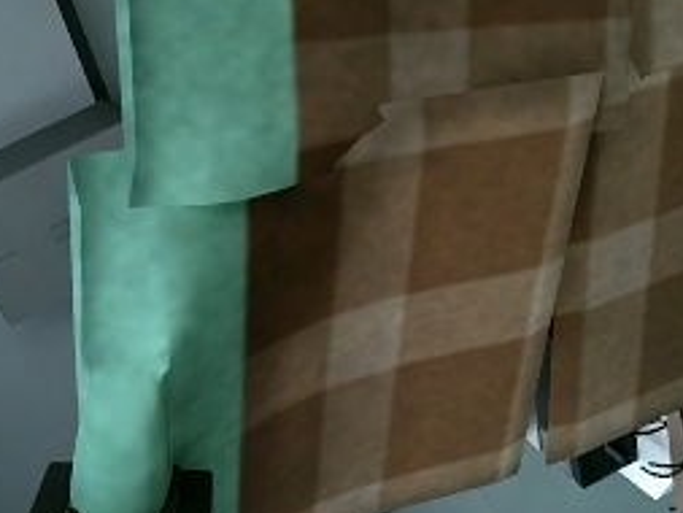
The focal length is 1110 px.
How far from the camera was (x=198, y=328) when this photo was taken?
0.15 m

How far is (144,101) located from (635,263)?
0.341ft

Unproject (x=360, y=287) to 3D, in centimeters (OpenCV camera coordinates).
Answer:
(0.3, 0.5, 17.7)

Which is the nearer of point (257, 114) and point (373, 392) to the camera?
point (257, 114)

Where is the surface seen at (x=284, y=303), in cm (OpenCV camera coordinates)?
(-0.9, 0.7, 16.7)

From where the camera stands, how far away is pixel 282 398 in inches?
6.96

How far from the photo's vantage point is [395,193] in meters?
0.17

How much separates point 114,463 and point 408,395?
70 mm

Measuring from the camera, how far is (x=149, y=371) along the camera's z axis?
14.5cm

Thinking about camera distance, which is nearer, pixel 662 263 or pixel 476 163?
pixel 476 163

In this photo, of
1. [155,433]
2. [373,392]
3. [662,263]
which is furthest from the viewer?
[662,263]

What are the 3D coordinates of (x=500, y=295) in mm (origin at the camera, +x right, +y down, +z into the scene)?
(26, 7, 193)

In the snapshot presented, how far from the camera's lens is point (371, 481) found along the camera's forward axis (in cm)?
20.3

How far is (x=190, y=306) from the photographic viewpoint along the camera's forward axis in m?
0.15

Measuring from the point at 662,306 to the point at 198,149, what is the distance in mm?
109

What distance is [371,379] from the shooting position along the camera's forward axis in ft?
0.62

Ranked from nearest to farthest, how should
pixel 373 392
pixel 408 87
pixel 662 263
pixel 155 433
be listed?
pixel 155 433, pixel 408 87, pixel 373 392, pixel 662 263

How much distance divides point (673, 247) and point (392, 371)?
0.06 meters

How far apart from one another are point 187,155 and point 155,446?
0.127ft

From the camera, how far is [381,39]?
16.3cm

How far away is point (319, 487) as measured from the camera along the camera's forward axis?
19.6 centimetres

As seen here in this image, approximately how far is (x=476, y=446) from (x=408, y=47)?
8.2cm

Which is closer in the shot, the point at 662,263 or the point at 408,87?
the point at 408,87
